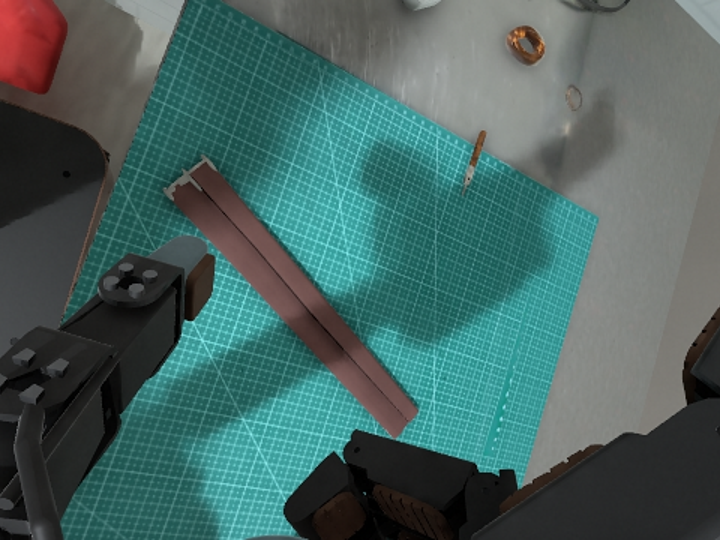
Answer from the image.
Operator: closer one? the reddish-brown strip at (309,315) / the spot at pixel (602,285)
Robot: the reddish-brown strip at (309,315)
Operator: what depth is the copper ring at (516,35) at
Report lengths in cm.
Robot: 43.0 cm
Operator: Kindly provide the distance between the copper ring at (516,35) and the reddish-brown strip at (309,315). Report lengths in cm.
Robot: 32.5 cm
Operator: Is the spot at pixel (512,246) nearer to the camera than the spot at pixel (609,246), or the other way round?
Robot: the spot at pixel (512,246)
Operator: how far away is the spot at pixel (605,245) from the spot at pixel (609,246)
Report lengths in cm.
Robot: 0.8 cm
Operator: Which one is farther, camera-wise: the spot at pixel (615,312) or the spot at pixel (512,525)?
Robot: the spot at pixel (615,312)
Operator: distance camera the spot at pixel (605,245)
Report lengths in cm.
Robot: 52.0 cm
